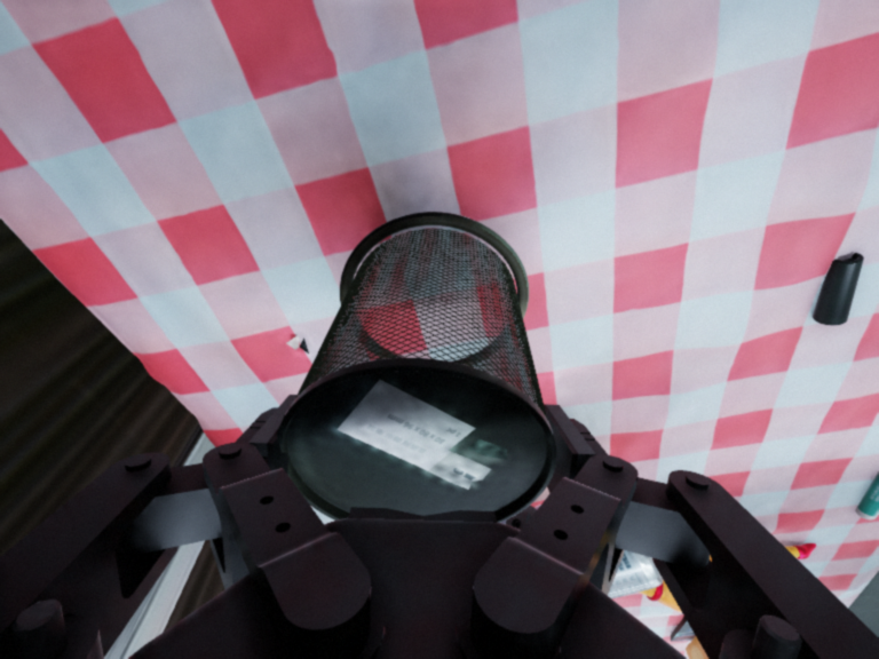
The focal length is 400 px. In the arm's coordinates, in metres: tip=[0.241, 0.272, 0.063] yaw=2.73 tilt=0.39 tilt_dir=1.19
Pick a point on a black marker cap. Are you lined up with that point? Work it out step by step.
Black marker cap: at (848, 275)
Going straight down, the gripper lands at: (427, 282)
Offset right in the picture ≈ 0.240 m
Offset up in the picture ≈ 0.022 m
Picture right, in the arm's axes = (cos(yaw), sin(yaw)) = (cos(2.73), sin(2.73)) = (-0.916, 0.400)
Picture up, in the arm's axes = (-sin(yaw), cos(yaw)) = (-0.400, -0.916)
Move = offset right × picture right + offset up × picture up = 0.240 × (-0.916, 0.400) + 0.022 × (-0.400, -0.916) = (-0.229, 0.076) m
Target = tip + move = (0.241, 0.272) + (-0.229, 0.076) = (0.012, 0.348) m
Length of the move = √((-0.229)² + 0.076²) = 0.241 m
Lined up (within 0.02 m)? 0.241 ≥ 0.02, so no
